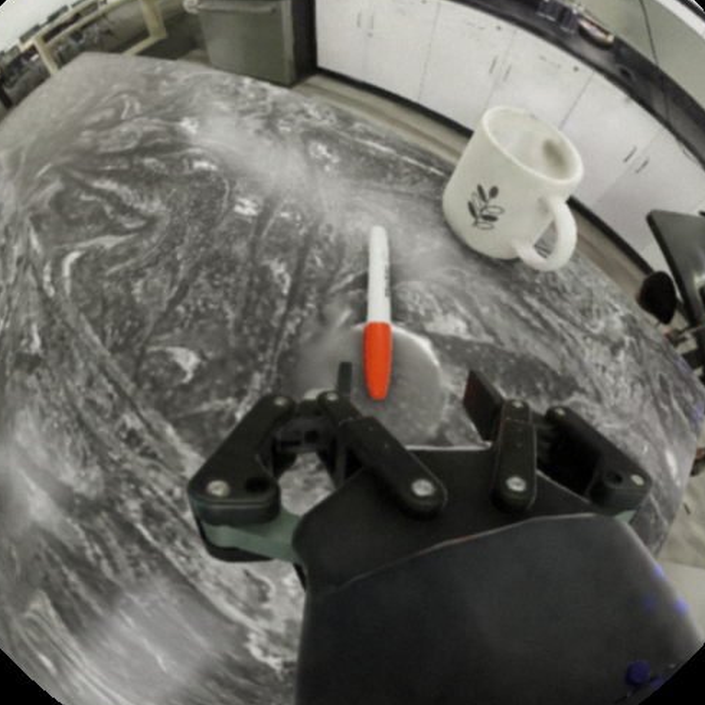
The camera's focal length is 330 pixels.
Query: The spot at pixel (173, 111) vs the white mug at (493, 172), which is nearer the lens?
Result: the white mug at (493, 172)
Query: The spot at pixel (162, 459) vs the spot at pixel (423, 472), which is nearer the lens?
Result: the spot at pixel (423, 472)
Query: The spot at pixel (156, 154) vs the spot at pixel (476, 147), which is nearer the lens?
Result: the spot at pixel (476, 147)
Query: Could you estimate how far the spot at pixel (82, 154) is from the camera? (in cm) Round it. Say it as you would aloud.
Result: thirty centimetres
